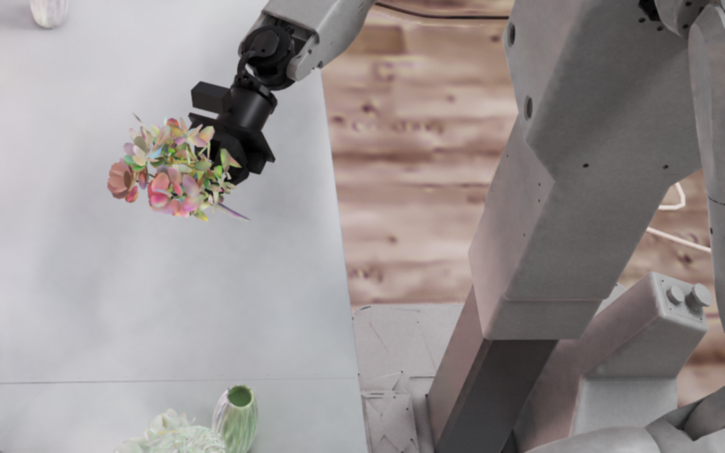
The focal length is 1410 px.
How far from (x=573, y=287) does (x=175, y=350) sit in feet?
1.82

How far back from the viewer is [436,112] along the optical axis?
3219mm

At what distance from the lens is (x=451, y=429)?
7.695ft

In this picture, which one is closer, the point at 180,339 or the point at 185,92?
the point at 180,339

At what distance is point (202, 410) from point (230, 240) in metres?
0.28

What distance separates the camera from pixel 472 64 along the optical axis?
3.33 metres

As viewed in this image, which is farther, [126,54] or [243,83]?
[126,54]

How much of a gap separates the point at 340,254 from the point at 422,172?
3.684 ft

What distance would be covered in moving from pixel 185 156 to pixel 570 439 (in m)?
0.53

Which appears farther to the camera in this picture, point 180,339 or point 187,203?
point 180,339

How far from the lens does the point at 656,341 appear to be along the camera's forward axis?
2208 mm

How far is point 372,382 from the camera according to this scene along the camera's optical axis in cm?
248.3

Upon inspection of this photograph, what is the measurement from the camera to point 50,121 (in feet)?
6.78

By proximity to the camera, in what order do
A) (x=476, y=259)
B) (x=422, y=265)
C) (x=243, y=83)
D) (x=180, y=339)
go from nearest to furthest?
1. (x=243, y=83)
2. (x=180, y=339)
3. (x=476, y=259)
4. (x=422, y=265)

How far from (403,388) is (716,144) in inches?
46.63

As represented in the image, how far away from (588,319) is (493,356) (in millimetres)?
176

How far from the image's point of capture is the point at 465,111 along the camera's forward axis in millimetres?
3236

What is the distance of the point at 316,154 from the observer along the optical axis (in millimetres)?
2110

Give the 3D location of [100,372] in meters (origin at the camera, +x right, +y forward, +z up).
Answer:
(-0.341, 1.833, -0.191)

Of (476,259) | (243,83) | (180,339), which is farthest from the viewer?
(476,259)

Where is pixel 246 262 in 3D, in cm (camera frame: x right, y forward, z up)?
(-16.3, 197.3, -5.1)

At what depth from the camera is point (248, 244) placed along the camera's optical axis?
1992 mm

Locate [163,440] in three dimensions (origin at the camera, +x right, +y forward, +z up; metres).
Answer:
(-0.215, 1.514, -0.231)
